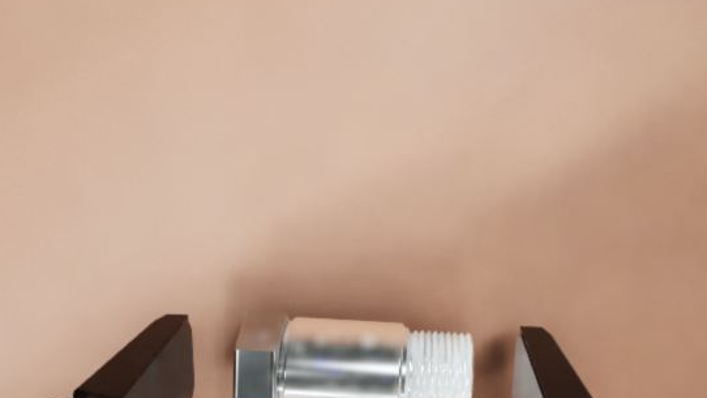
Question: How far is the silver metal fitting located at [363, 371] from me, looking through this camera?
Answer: The silver metal fitting located at [363, 371] sits about 0.149 metres away.

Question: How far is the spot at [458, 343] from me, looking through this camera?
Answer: The spot at [458, 343] sits about 0.154 metres away.

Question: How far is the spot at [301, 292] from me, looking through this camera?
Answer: The spot at [301, 292] sits about 0.171 metres away.

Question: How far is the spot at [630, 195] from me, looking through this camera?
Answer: The spot at [630, 195] sits about 0.161 metres away.

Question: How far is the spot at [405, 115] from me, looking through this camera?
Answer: The spot at [405, 115] sits about 0.164 metres away.

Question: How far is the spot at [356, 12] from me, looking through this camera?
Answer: The spot at [356, 12] sits about 0.162 metres away.

